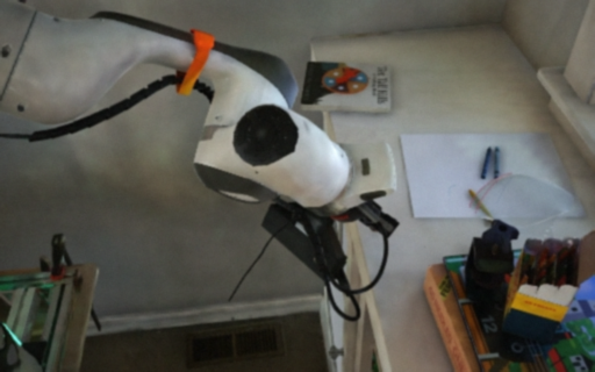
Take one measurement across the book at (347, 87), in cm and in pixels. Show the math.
True span ≈ 18.1 cm
Opposite edges: (303, 85), (390, 89)
Span in the image = √((390 - 303)² + (89 - 85)²) = 87 px
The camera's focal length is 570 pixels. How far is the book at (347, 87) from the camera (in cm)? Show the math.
Depth = focal length · true span / span in the image = 570 · 18.1 / 87 = 118.6 cm
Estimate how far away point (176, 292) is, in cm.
198.1
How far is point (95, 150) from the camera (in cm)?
151.5
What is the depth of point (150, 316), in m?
2.036
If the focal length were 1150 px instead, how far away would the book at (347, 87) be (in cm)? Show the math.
Depth = focal length · true span / span in the image = 1150 · 18.1 / 87 = 239.3 cm
